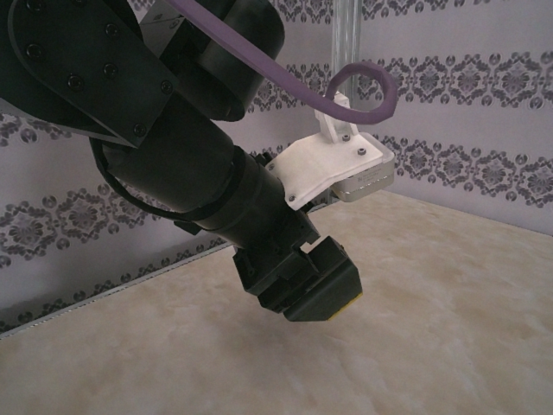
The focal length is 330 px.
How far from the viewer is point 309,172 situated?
0.727ft

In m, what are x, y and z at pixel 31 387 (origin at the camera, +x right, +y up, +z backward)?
(-0.198, -0.146, -0.271)

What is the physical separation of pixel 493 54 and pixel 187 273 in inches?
20.14

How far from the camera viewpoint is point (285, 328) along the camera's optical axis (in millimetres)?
321

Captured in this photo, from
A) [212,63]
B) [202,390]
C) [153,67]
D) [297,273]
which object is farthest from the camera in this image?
[202,390]

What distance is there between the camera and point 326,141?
0.779 ft

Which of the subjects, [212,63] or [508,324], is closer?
[212,63]

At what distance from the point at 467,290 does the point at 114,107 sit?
1.250 ft

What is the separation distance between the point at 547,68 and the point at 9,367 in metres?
0.674

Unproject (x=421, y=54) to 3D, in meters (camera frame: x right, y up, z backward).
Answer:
(0.233, 0.246, -0.538)

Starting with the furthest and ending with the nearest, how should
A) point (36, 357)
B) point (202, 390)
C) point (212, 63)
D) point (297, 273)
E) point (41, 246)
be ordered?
1. point (41, 246)
2. point (36, 357)
3. point (202, 390)
4. point (297, 273)
5. point (212, 63)

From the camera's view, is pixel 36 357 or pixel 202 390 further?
pixel 36 357

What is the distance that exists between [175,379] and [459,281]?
1.031 ft

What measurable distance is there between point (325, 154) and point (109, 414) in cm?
24.7

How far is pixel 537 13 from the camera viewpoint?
421 millimetres

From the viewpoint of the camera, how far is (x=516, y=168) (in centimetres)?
48.3

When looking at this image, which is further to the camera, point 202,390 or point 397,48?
point 397,48

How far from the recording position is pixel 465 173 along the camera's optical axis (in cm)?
53.7

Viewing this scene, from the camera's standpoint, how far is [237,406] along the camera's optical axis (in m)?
0.249

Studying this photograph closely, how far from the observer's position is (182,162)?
16.9 cm

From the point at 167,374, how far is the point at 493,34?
1.879 ft

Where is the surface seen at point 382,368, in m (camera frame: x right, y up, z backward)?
(0.087, -0.133, -0.276)

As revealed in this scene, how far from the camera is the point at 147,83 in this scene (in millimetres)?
133
